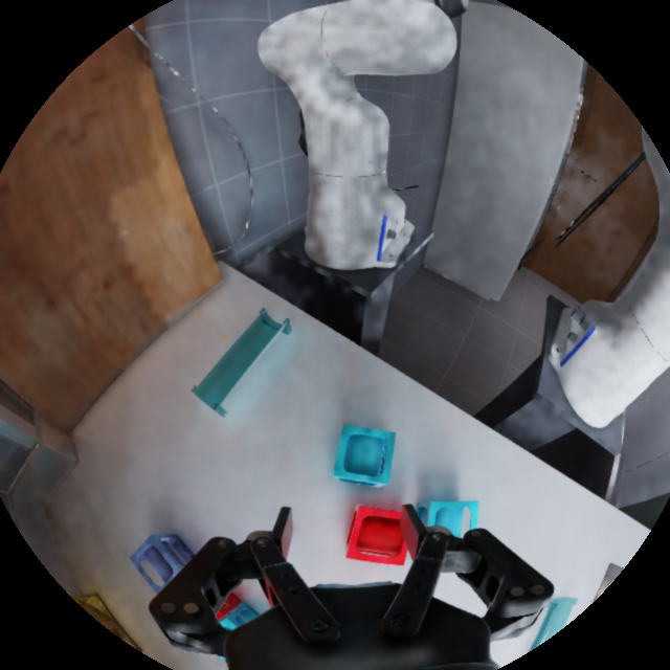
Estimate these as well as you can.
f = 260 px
How far off is the red cube @ (378,522) from the purple cube @ (159,554), in centimetres? Tell me briefly.
19.8cm

How far off is the translucent teal slab @ (263,334) from the turquoise cube @ (364,458), in centimetres? Tell me briefly.
19.5cm

How far off is the spot at pixel (340,565) from the spot at pixel (510,173), in centimetres? Tell me briefly.
150.7cm

How far off is the spot at pixel (386,327) from the spot at pixel (72,222), in centimetres? Tell me briefly.
133.7cm

How far off is the spot at pixel (243,166) from the spot at pixel (533,332), in centimetres? Tell me briefly.
176.7cm

How much distance separates the camera from the red cube @ (378,522), in centimetres? Tell me briefly.
16.1cm from the camera.

